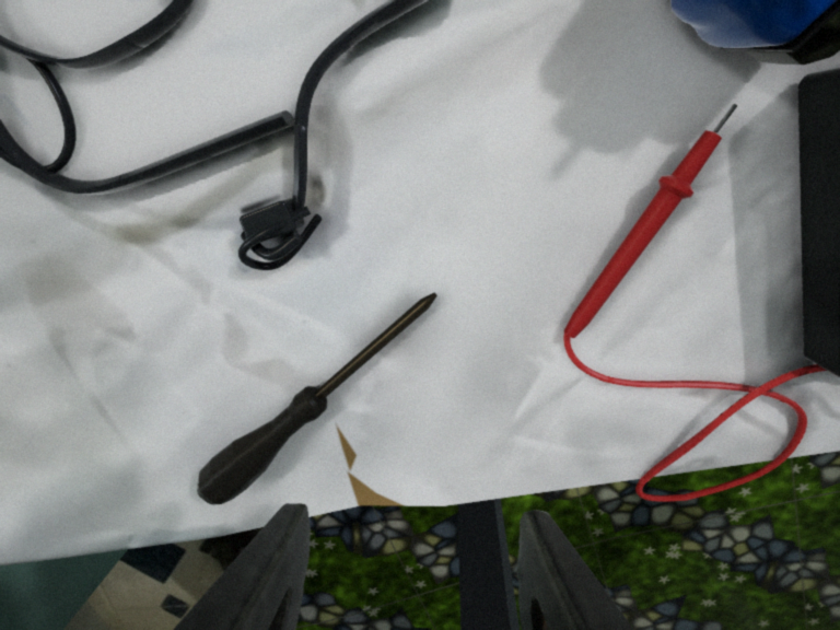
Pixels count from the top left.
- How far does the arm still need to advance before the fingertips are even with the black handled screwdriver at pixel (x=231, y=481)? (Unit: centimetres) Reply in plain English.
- Counting only the direction the gripper points, the black handled screwdriver at pixel (x=231, y=481) is ahead of the jaw tips by 9.1 centimetres.
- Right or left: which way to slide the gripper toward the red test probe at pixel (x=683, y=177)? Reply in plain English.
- Horizontally, the red test probe at pixel (x=683, y=177) is offset from the gripper to the right.
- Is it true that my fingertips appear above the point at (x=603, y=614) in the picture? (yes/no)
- Yes.
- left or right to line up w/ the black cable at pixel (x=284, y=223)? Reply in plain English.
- In this image, the black cable at pixel (x=284, y=223) sits on the gripper's left.
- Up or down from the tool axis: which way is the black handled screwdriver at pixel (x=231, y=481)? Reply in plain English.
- For pointing at the black handled screwdriver at pixel (x=231, y=481), the required vertical shift in the gripper's own frame is down.
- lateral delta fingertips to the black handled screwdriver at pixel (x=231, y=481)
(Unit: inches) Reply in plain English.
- I need to move sideways to line up with the black handled screwdriver at pixel (x=231, y=481), and the move is 3.8 inches to the left.
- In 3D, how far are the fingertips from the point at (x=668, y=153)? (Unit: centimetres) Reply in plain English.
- The gap between the jaw tips and the point at (x=668, y=153) is about 16.9 centimetres.
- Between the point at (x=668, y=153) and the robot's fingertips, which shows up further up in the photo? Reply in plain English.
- The point at (x=668, y=153) is further up in the photo.
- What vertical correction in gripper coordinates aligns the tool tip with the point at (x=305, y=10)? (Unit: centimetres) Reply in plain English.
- The up/down move of the end effector in its own frame that lines it up with the point at (x=305, y=10) is 11.1 centimetres up.
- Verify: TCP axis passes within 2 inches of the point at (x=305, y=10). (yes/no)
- No.
